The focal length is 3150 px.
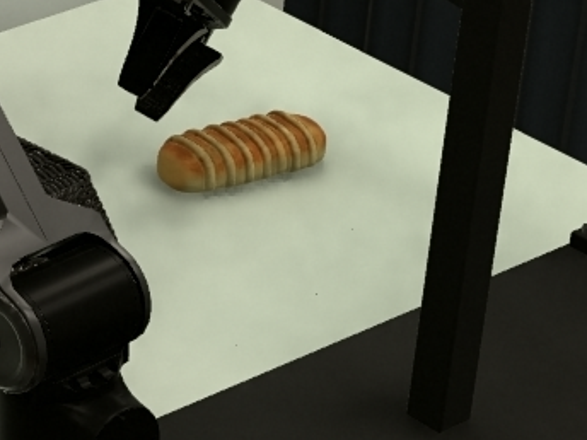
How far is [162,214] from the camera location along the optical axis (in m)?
2.452

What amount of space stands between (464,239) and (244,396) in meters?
0.186

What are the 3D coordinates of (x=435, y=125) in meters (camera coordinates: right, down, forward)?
(0.119, -0.079, 2.640)

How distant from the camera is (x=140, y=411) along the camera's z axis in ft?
5.774

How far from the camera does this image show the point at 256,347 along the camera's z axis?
2.284m

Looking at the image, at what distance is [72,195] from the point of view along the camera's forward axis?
7.407 feet

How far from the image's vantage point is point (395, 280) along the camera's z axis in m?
2.394

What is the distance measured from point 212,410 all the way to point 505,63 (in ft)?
0.972

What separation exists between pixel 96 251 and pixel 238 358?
50.8 centimetres

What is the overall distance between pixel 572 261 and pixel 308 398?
0.285 m

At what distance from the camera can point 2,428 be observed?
177.1 centimetres

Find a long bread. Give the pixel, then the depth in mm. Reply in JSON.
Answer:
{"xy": [234, 164], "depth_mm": 2486}

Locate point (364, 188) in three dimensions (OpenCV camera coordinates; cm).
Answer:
(5.7, -2.5, 252.5)

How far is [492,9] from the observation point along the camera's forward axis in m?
1.841

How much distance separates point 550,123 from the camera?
367.6 cm
